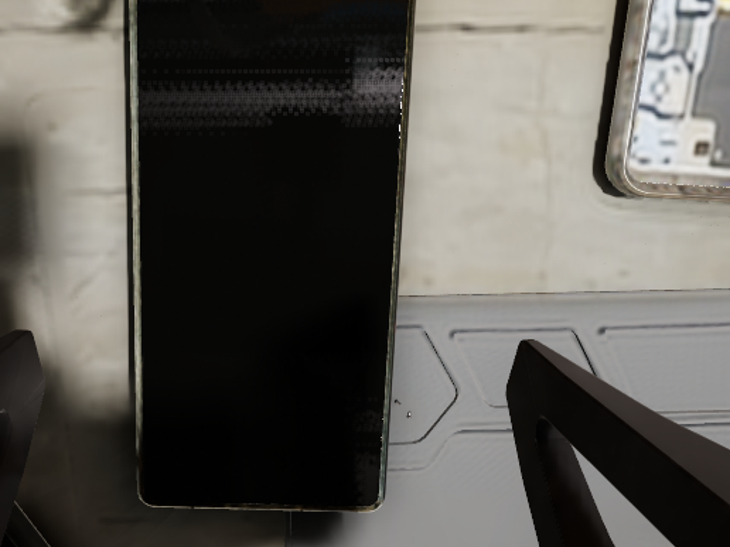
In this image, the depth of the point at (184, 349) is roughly 18 cm.
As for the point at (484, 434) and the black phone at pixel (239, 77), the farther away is the point at (484, 434).
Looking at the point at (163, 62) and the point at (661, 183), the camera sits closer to the point at (163, 62).
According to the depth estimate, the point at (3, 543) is 19 cm from the camera.
